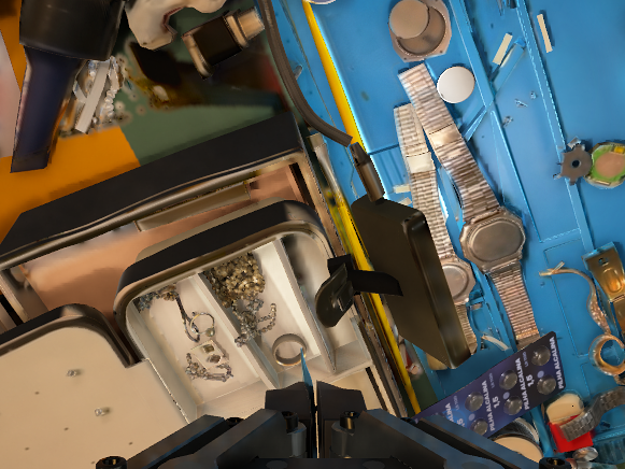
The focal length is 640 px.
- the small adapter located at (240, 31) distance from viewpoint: 32.4cm
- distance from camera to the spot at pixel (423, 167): 36.2cm
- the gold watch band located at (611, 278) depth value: 39.3cm
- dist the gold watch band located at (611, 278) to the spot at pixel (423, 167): 13.7cm
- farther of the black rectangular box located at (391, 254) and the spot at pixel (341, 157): The spot at pixel (341, 157)
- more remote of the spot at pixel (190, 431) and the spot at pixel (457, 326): The spot at pixel (457, 326)
